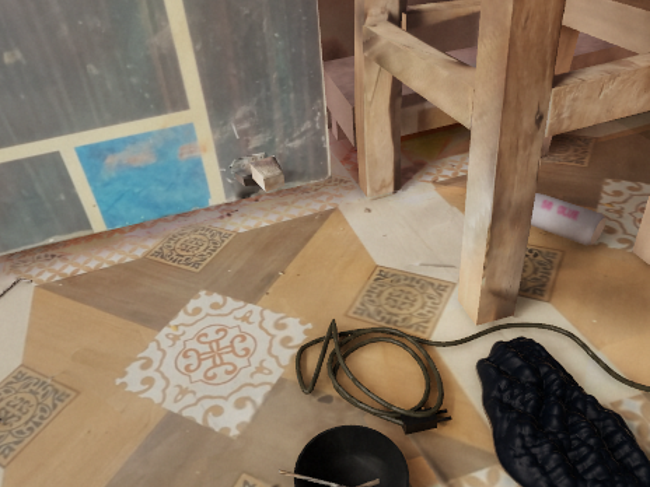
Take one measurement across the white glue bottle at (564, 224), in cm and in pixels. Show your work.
Real span ≈ 4.5 cm
Opposite edges: (561, 236), (571, 204)
Apparent span = √((571 − 561)² + (236 − 204)²) = 34 px
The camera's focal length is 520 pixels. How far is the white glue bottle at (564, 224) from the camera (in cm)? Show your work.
Distance = focal length × real span / apparent span = 520 × 4.5 / 34 = 68.8 cm
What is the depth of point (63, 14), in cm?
60.0
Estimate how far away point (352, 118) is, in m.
0.850
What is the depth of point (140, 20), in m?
0.621
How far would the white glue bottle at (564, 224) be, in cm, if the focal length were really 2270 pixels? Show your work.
Distance = focal length × real span / apparent span = 2270 × 4.5 / 34 = 300.4 cm
